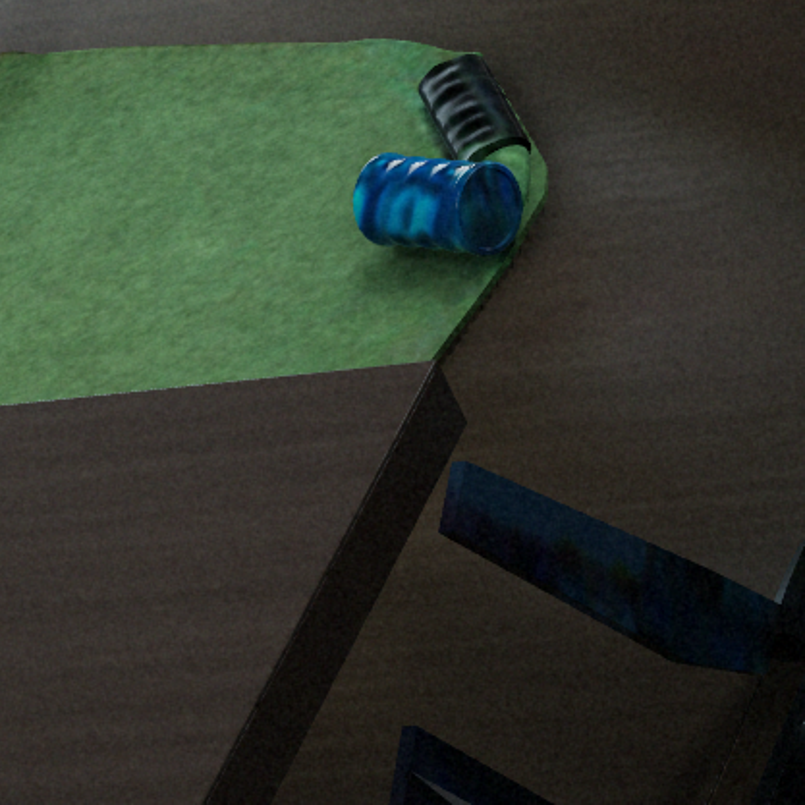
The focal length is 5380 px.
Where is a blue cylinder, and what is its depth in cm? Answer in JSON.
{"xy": [485, 213], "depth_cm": 125.5}
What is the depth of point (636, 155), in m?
1.28
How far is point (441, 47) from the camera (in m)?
1.36
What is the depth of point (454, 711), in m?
1.12
